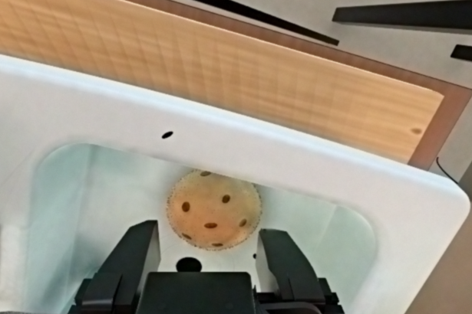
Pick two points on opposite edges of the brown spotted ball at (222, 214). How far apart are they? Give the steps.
True size ≈ 5.3 cm
Edge pixels: (167, 200), (258, 223)
Size in pixels = √((258 - 167)² + (223 - 200)²) = 94 px
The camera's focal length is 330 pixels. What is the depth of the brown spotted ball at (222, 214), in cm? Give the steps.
Depth = focal length · true size / size in pixels = 330 · 5.3 / 94 = 18.6 cm
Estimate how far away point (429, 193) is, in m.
0.14
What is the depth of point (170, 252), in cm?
22.9
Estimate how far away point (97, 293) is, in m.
0.12
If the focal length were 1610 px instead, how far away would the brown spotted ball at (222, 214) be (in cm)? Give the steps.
Depth = focal length · true size / size in pixels = 1610 · 5.3 / 94 = 90.8 cm
